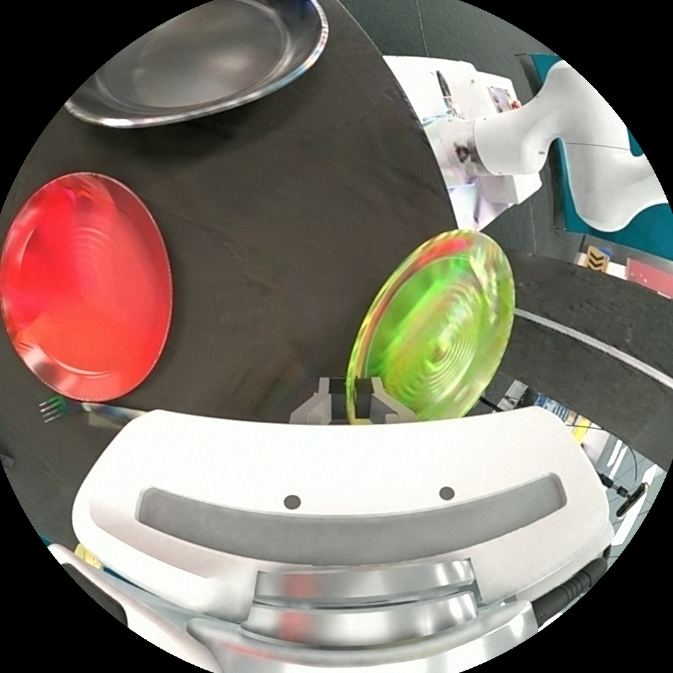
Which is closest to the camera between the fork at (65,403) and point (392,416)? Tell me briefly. Between the fork at (65,403) and point (392,416), the lens is nearest to point (392,416).
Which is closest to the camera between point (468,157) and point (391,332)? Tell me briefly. Between point (468,157) and point (391,332), the lens is nearest to point (391,332).
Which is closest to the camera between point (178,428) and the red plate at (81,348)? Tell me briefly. Between point (178,428) and the red plate at (81,348), the lens is nearest to point (178,428).
